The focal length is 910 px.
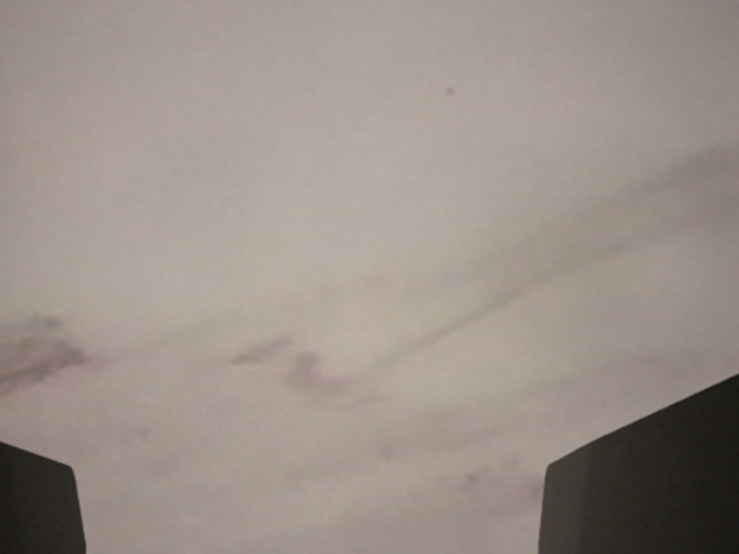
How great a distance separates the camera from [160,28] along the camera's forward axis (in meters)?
0.410

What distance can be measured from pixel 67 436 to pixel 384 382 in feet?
0.382

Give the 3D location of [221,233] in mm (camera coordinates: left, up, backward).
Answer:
(59, 17, -363)

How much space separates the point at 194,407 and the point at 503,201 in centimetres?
14.7

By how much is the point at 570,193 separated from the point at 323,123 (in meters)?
0.107

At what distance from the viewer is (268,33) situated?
0.408m

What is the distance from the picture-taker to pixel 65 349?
1.120 feet

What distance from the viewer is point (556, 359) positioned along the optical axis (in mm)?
339

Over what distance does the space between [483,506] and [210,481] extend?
96 mm

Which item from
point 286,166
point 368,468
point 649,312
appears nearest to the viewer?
point 368,468

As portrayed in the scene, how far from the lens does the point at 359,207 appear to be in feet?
1.209

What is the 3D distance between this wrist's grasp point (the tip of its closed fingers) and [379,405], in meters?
0.239

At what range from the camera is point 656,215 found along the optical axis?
366 millimetres

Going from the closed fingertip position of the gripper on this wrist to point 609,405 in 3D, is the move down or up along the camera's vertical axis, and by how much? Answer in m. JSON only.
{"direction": "down", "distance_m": 0.023}

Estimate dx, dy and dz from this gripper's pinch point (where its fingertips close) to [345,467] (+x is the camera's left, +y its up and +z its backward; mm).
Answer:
(2, -44, -228)

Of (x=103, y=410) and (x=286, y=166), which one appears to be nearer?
(x=103, y=410)

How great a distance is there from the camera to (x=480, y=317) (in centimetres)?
34.7

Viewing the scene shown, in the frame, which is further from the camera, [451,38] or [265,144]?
[451,38]

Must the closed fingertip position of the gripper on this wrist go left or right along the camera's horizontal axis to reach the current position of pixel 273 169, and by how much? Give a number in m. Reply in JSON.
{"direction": "left", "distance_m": 0.034}

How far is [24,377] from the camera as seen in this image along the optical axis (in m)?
0.337

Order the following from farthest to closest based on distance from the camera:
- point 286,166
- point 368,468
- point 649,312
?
point 286,166
point 649,312
point 368,468

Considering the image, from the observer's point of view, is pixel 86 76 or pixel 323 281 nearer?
pixel 323 281

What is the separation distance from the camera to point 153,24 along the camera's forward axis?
411 millimetres

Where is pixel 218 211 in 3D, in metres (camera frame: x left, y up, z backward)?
(0.061, 0.027, -0.368)

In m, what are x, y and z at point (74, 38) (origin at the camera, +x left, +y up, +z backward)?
(0.133, 0.108, -0.408)

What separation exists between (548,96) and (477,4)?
0.193 feet

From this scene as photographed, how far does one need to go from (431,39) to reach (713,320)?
0.562 ft
